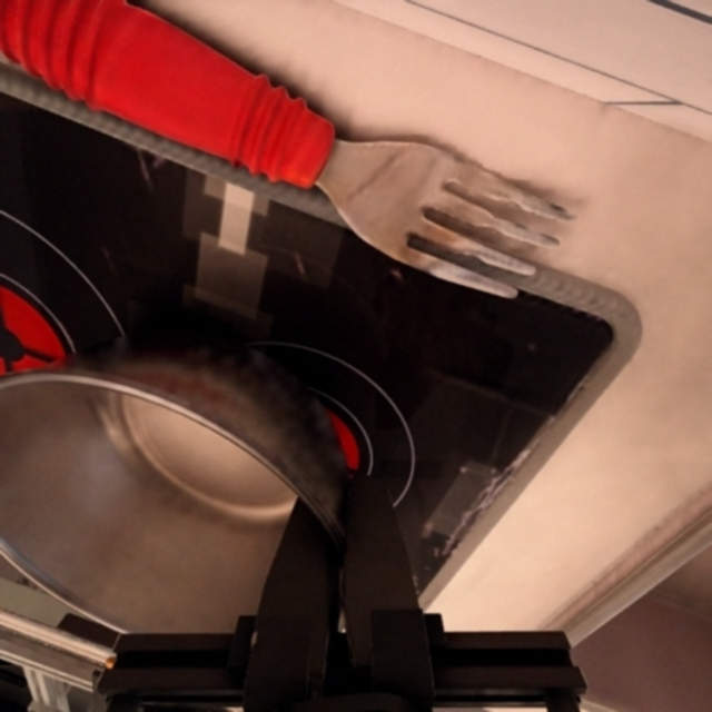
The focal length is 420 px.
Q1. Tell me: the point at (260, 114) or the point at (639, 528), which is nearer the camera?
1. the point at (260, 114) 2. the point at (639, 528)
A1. 1. the point at (260, 114)

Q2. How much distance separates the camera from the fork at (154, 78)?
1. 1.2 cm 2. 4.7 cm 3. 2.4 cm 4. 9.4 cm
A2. 4. 9.4 cm

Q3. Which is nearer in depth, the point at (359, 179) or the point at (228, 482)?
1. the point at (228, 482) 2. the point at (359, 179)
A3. 2. the point at (359, 179)

